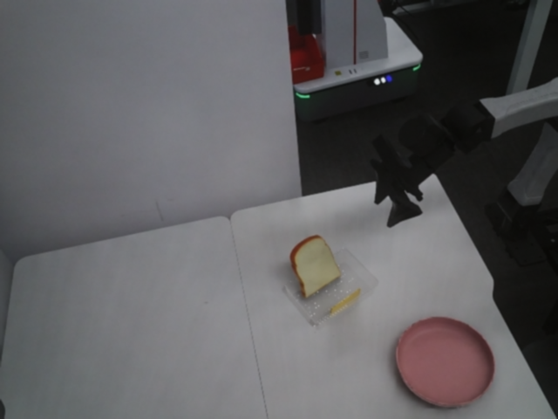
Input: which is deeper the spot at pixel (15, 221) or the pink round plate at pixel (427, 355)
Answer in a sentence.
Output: I think the spot at pixel (15, 221).
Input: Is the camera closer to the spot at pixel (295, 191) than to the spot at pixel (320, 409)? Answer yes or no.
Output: No.
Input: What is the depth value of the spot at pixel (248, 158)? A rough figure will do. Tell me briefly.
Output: About 5 feet from the camera.
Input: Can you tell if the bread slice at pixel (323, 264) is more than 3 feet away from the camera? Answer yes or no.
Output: Yes.
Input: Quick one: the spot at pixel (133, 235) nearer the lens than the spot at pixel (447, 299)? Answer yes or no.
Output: No.
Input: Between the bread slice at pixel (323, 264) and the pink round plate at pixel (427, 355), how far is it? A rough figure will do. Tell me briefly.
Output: roughly 1 foot
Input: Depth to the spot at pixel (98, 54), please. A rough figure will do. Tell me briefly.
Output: About 4 feet from the camera.
